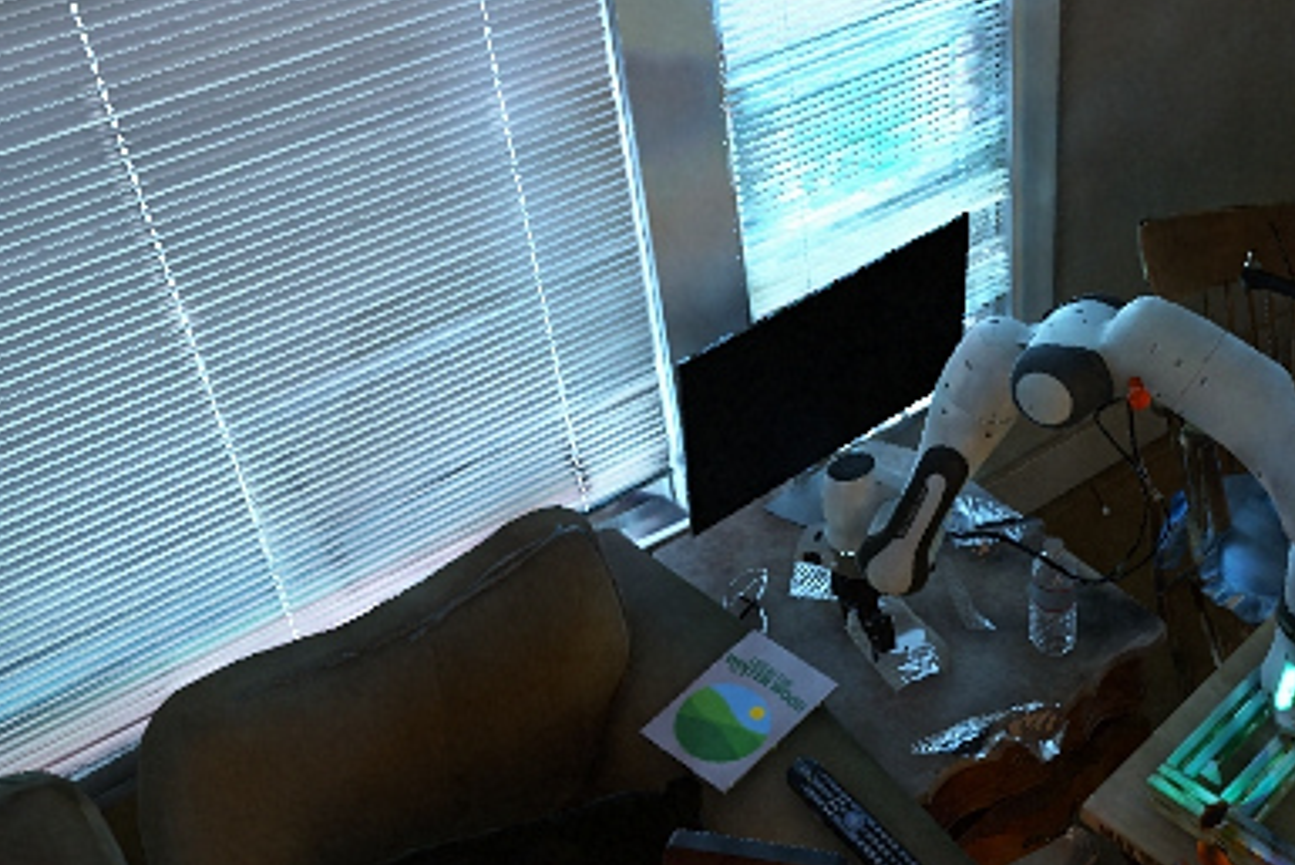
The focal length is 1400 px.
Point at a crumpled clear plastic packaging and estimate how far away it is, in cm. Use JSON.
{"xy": [1034, 728], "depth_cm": 193.5}
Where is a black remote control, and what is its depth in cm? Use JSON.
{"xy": [805, 772], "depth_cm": 173.1}
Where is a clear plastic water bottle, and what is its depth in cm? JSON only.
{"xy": [1061, 607], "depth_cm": 201.8}
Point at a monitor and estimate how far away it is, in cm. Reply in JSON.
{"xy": [748, 382], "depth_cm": 215.8}
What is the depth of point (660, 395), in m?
2.435
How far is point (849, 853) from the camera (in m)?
1.668
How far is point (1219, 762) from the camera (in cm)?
168.2
